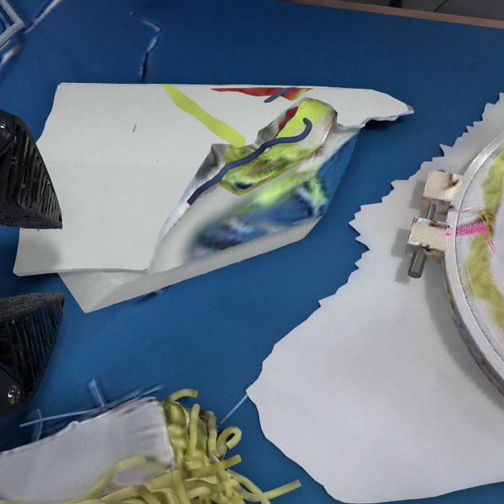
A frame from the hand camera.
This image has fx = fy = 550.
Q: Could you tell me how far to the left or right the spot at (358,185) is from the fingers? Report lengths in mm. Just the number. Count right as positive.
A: +115
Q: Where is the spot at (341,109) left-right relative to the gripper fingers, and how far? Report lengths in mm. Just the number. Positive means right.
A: +108
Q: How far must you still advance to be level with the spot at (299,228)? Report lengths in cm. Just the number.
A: 3.8
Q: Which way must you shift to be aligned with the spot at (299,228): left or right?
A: right
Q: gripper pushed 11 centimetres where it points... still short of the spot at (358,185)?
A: no
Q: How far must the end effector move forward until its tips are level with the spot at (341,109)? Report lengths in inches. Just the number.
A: 2.1
